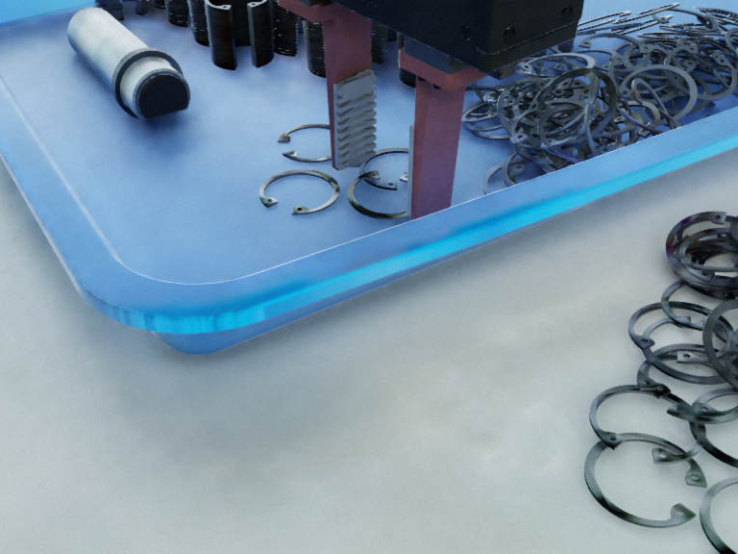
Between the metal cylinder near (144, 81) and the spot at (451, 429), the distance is 0.233 meters.
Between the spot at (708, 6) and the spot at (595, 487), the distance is 0.389 meters.
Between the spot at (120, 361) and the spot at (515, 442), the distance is 0.139 meters.
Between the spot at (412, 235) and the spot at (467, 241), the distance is 0.021 meters.
